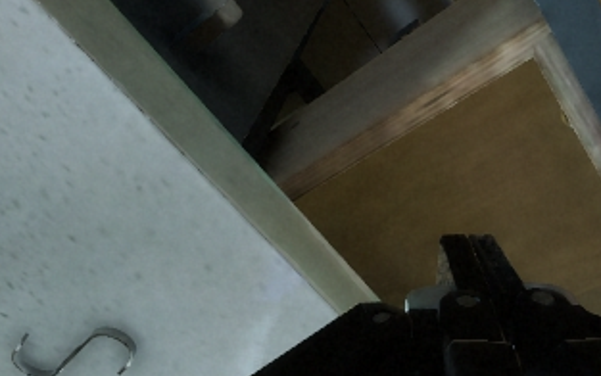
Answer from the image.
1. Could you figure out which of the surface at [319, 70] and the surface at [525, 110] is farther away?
The surface at [319, 70] is the farther one.
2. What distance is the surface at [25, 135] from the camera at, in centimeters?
The depth is 25.0 cm.
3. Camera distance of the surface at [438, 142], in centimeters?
38.1 cm from the camera.
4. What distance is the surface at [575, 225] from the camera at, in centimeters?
About 39.0 cm from the camera.
